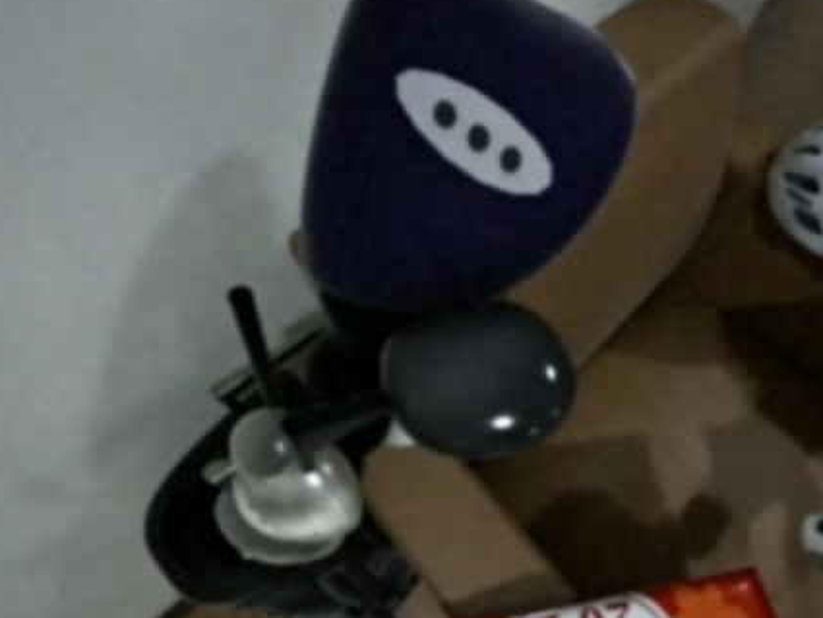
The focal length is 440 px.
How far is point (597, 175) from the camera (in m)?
0.181
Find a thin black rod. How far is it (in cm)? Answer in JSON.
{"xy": [252, 338], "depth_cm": 19.3}
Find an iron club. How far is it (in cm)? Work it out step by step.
Position in the image: (268, 442)
Edges: (239, 420), (255, 484)
Size in pixels = √((255 − 239)² + (484 − 420)²) = 66 px
Physical size ≈ 3.9 cm
Distance = focal length × physical size / size in pixels = 440 × 3.9 / 66 = 26.0 cm
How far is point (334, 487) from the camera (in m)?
0.265
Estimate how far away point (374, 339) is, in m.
0.237
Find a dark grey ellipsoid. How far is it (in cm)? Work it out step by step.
Position in the image: (504, 361)
Edges: (421, 313), (433, 452)
Size in pixels = √((433 − 421)² + (452 − 313)²) = 140 px
Physical size ≈ 6.2 cm
Distance = focal length × physical size / size in pixels = 440 × 6.2 / 140 = 19.5 cm
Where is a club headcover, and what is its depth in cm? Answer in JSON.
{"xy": [510, 146], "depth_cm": 16.8}
